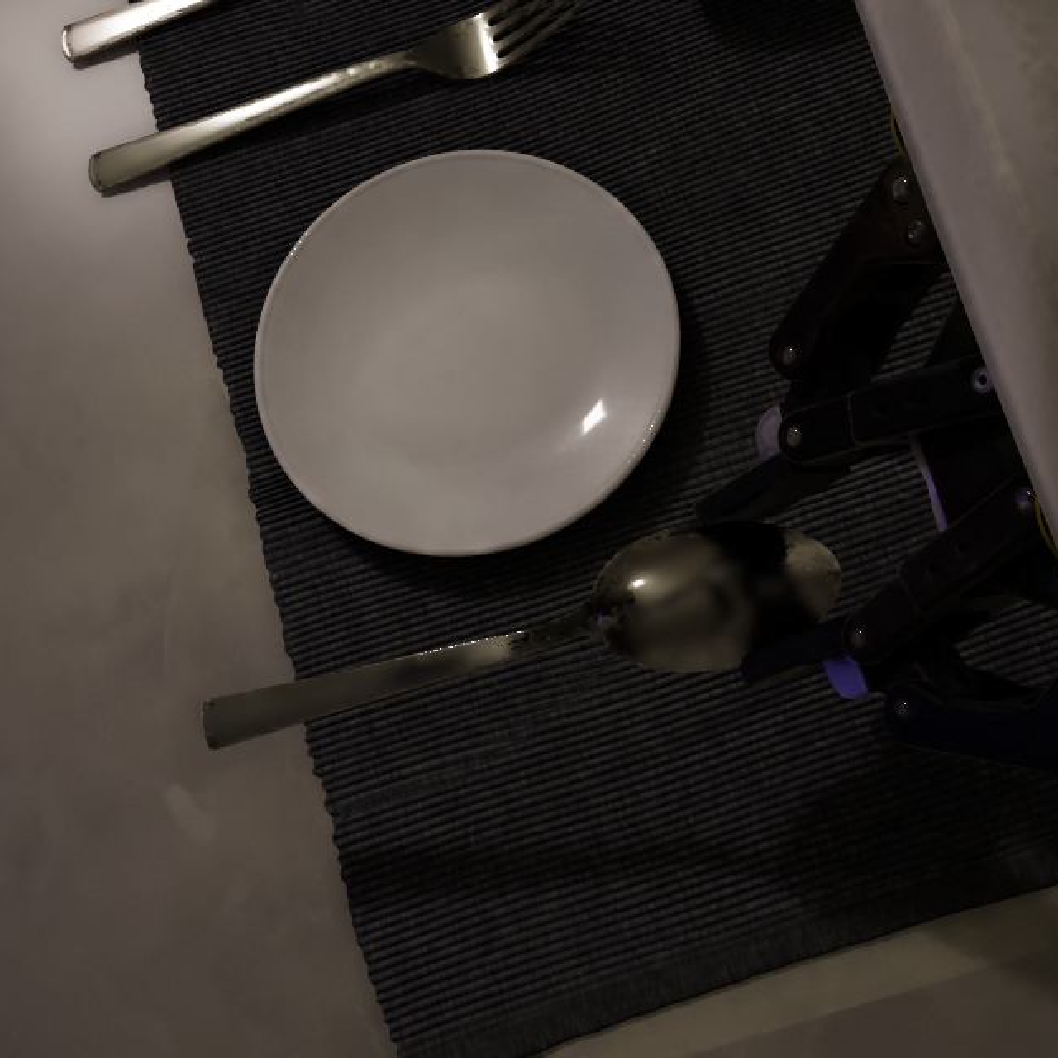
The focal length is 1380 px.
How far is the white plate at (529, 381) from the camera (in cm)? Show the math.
Actual size ~ 13.9 cm
Edge pixels: (254, 353), (679, 353)
Apparent size = 679 - 254 = 425 px
Depth = focal length * actual size / apparent size = 1380 * 13.9 / 425 = 45.1 cm
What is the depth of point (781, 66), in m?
0.465
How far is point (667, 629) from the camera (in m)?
0.347
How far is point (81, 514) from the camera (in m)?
0.473
